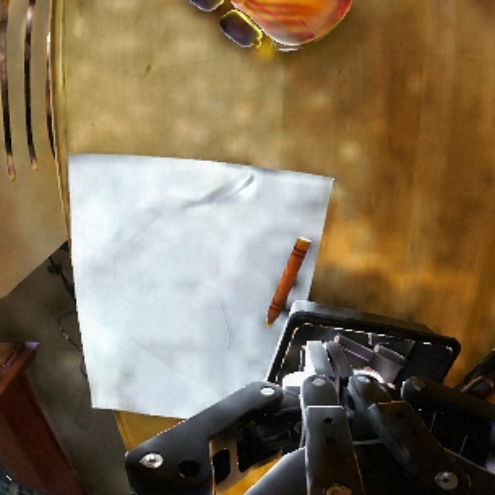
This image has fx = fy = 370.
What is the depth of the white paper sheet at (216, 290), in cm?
34.1
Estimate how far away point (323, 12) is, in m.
0.180
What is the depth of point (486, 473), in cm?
7.4
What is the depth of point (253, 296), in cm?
32.4
